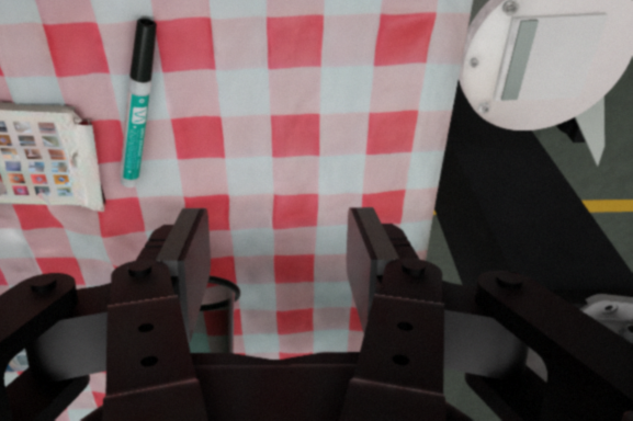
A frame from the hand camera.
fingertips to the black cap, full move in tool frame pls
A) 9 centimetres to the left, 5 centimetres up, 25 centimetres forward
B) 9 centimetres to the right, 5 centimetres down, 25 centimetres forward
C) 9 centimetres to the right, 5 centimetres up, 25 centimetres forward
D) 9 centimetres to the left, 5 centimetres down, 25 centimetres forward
A

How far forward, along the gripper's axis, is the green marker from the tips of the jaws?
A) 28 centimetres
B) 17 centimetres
A

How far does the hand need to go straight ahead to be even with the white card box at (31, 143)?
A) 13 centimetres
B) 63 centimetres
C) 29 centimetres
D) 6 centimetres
C

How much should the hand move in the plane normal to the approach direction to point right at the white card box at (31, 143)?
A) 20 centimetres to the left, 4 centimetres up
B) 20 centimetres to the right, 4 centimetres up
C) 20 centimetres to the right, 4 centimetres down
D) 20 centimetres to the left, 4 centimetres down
D

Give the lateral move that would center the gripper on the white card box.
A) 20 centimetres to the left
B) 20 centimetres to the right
A

